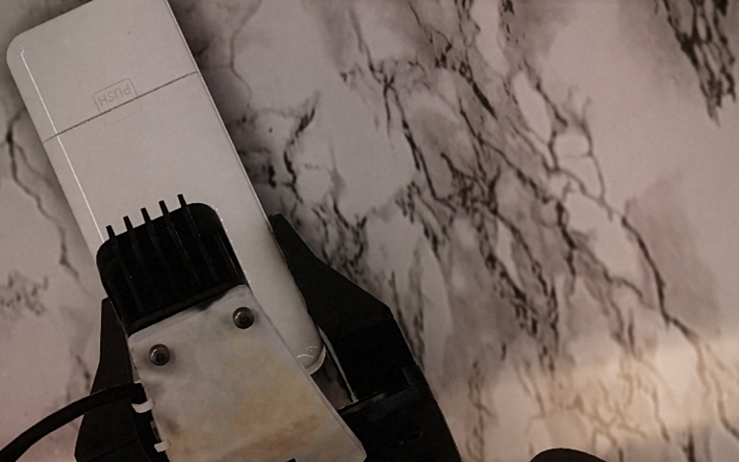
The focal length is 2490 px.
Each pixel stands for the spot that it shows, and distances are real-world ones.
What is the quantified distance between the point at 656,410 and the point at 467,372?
0.064m

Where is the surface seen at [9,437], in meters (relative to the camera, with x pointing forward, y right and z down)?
(0.801, -0.116, 0.066)

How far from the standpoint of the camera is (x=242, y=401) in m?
0.673

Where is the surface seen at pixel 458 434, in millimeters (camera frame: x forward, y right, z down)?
(811, 29, 66)

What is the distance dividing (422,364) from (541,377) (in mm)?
39

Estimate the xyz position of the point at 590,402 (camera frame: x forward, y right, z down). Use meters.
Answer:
(0.815, 0.072, 0.056)

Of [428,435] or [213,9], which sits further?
[213,9]

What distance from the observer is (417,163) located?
82.0 centimetres

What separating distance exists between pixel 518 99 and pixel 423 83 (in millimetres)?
32

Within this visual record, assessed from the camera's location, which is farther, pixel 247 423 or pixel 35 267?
pixel 35 267

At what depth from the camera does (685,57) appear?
2.723 ft

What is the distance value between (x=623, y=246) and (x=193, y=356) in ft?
0.678

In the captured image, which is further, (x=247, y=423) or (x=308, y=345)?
(x=308, y=345)

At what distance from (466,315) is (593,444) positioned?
59 millimetres

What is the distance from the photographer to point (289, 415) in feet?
2.223

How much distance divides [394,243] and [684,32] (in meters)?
0.121

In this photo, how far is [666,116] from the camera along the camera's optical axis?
0.827 meters

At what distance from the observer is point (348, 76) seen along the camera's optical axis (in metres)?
0.822

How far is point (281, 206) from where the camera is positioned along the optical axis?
0.815 meters

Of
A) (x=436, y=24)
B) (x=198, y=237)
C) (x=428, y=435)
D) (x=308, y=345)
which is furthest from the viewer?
(x=436, y=24)

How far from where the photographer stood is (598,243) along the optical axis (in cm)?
82.1

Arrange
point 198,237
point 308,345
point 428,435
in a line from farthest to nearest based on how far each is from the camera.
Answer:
point 308,345, point 428,435, point 198,237

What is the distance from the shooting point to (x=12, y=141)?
2.663 ft
